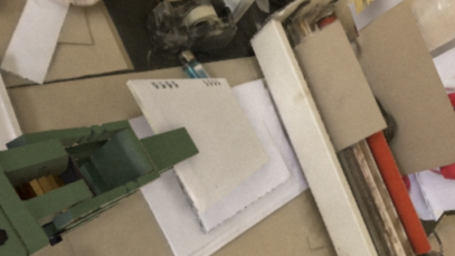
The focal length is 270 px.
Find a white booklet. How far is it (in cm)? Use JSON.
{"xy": [205, 102], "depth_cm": 26.4}
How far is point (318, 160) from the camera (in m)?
0.328
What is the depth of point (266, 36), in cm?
33.7
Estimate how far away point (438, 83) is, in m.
0.329
